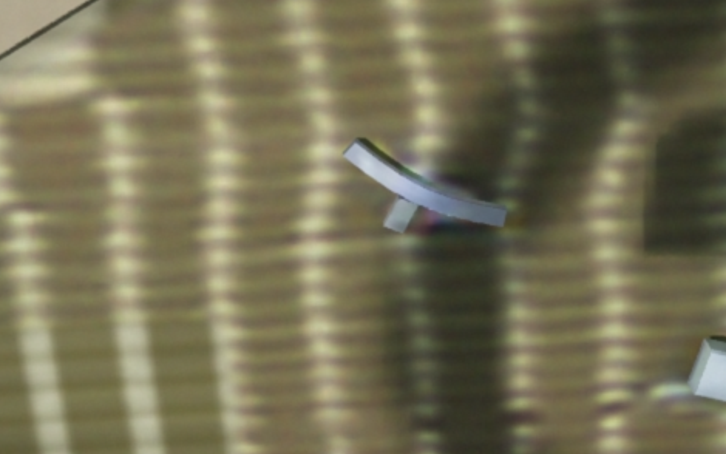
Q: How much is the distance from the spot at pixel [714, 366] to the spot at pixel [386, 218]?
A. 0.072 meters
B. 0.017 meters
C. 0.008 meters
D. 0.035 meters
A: A
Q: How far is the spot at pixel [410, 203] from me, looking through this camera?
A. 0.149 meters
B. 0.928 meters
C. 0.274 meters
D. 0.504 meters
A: C
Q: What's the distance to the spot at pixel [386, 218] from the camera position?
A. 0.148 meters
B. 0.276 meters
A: B
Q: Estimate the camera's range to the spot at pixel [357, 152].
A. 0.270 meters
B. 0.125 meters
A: A
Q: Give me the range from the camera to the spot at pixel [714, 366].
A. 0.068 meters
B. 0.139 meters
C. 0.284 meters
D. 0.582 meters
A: C
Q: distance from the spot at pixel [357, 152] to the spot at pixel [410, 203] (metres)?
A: 0.015 meters
